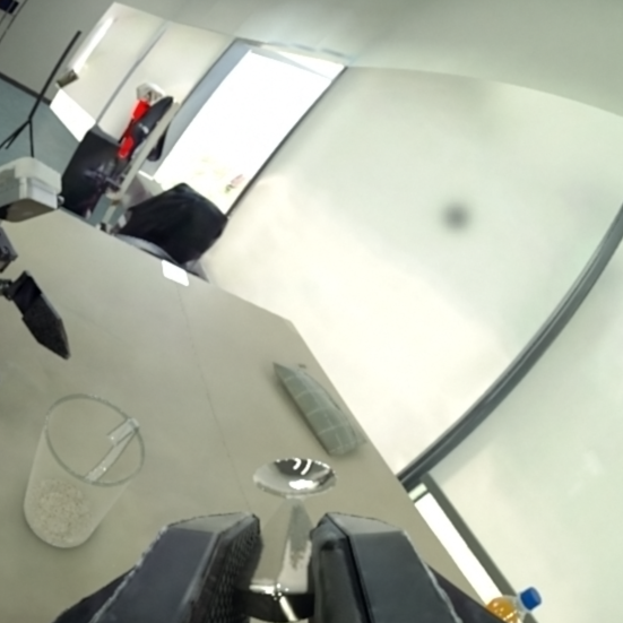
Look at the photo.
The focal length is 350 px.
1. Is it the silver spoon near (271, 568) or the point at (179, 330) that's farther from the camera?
point at (179, 330)
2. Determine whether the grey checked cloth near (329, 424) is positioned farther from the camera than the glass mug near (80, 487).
Yes
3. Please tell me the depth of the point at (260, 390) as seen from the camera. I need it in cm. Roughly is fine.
59
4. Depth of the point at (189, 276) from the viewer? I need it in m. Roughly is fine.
0.77
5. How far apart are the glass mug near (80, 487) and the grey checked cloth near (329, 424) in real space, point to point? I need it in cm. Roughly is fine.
49
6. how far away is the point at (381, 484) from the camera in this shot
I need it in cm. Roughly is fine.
59
